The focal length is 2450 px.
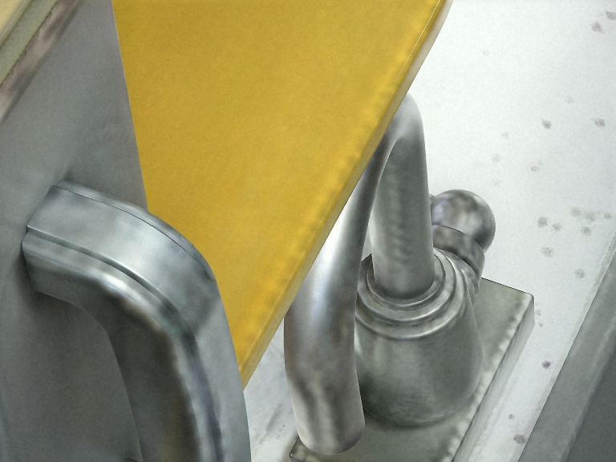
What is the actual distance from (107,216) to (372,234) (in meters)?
0.332

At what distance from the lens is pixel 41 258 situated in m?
0.413

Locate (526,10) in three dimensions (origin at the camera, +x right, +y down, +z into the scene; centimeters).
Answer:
(8.2, -8.3, 92.6)

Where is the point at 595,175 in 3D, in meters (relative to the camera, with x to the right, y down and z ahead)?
(0.103, -0.020, 0.880)

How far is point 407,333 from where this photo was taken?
76.6 cm

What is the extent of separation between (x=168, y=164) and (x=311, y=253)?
4.2cm

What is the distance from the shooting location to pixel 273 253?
57.0 centimetres

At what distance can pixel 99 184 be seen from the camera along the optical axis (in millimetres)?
439

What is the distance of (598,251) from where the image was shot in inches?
33.91

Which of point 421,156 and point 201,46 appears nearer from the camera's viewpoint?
point 201,46

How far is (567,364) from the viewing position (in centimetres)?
83.2

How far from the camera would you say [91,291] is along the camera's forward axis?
41.4 centimetres

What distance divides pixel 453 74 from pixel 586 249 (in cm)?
9.1

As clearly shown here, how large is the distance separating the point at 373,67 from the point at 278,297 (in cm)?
7.0

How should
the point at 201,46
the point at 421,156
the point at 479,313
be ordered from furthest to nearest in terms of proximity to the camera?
1. the point at 479,313
2. the point at 421,156
3. the point at 201,46

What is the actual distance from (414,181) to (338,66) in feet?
0.391

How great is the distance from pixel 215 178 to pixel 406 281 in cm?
18.0

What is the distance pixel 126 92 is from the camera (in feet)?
1.431

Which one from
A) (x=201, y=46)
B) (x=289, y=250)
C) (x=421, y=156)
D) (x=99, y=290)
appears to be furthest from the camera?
(x=421, y=156)

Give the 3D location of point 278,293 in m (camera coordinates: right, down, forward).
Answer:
(-0.007, 0.014, 0.564)

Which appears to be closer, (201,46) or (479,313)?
(201,46)

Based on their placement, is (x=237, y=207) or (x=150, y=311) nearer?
(x=150, y=311)

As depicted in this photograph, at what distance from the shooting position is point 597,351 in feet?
2.739
